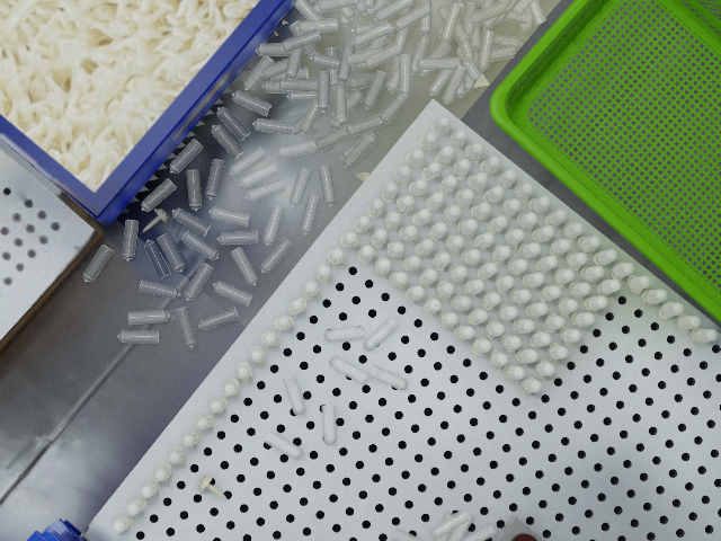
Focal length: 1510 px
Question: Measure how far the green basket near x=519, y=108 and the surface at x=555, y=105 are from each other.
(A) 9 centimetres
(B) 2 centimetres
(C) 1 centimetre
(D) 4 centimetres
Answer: (D) 4 centimetres

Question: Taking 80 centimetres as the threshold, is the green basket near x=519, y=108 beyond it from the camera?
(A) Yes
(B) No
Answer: (A) Yes

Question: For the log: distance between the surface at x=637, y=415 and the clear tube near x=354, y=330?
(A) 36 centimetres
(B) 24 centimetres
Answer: (A) 36 centimetres

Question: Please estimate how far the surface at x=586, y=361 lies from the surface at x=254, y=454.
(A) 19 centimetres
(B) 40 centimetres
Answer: (B) 40 centimetres

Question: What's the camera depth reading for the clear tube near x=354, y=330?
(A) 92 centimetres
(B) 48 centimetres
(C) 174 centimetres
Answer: (C) 174 centimetres

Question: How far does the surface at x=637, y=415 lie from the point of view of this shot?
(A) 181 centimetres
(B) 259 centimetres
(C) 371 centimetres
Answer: (A) 181 centimetres

